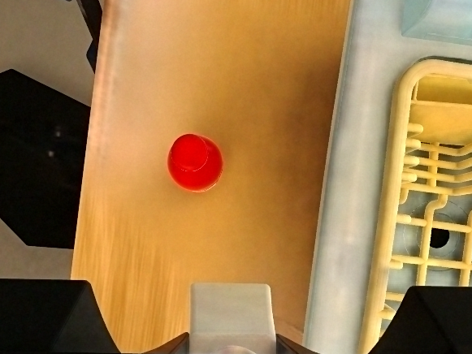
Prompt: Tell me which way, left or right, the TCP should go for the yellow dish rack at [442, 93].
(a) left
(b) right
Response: (b)

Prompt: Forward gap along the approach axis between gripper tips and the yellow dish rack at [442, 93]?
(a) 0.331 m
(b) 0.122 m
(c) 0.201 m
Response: (b)

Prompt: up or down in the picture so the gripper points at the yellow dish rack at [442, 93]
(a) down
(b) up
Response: (b)

